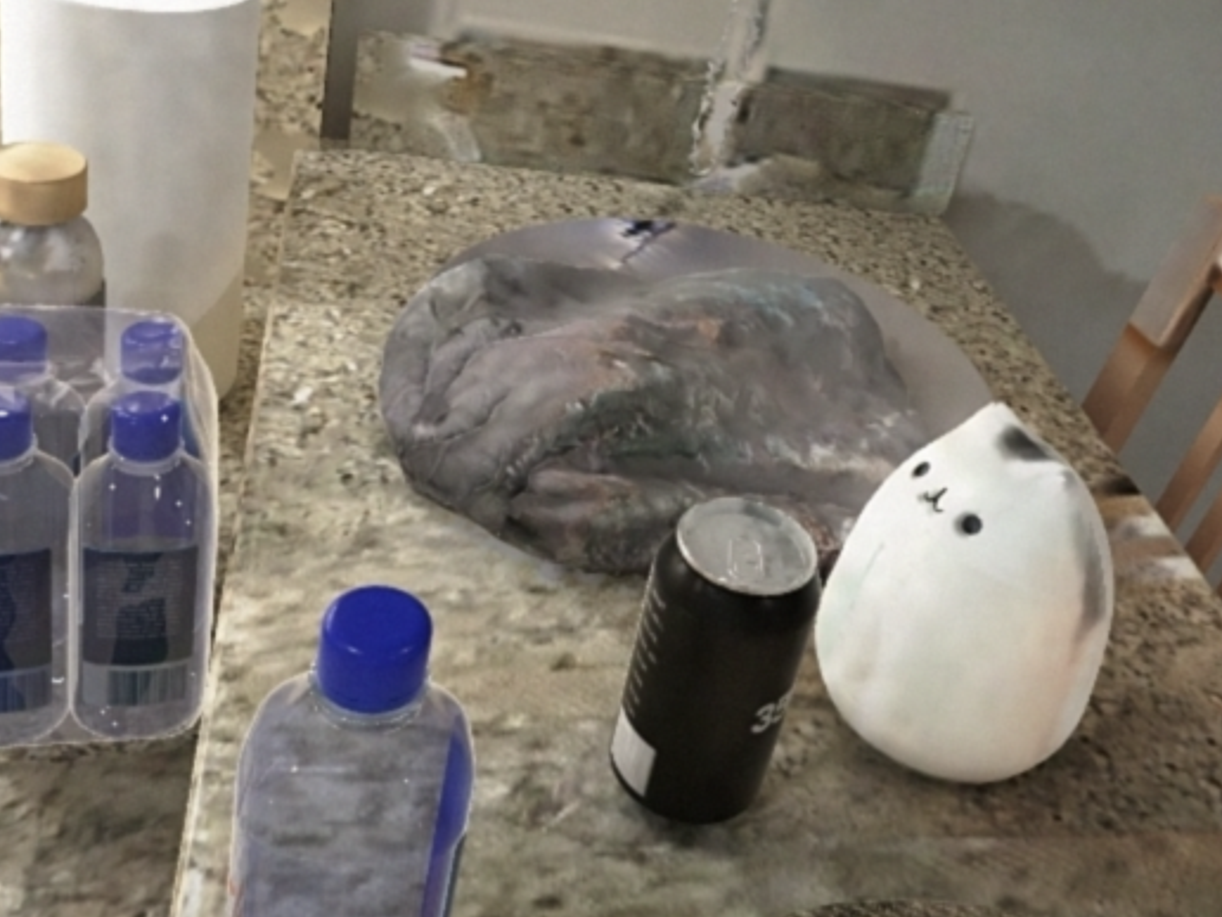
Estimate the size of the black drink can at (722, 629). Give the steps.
Physical size ~ 12.8 cm
Edge pixels: (669, 819), (759, 502)
Apparent size = sqrt((759 - 669)**2 + (819 - 502)**2) = 330 px
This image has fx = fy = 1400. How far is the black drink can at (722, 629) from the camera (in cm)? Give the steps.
Distance from the camera = focal length * physical size / apparent size = 1400 * 12.8 / 330 = 54.3 cm
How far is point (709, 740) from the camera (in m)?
0.529
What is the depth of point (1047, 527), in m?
0.561
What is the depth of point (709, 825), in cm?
56.1
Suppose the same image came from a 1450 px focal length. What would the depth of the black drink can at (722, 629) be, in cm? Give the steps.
Distance from the camera = focal length * physical size / apparent size = 1450 * 12.8 / 330 = 56.2 cm
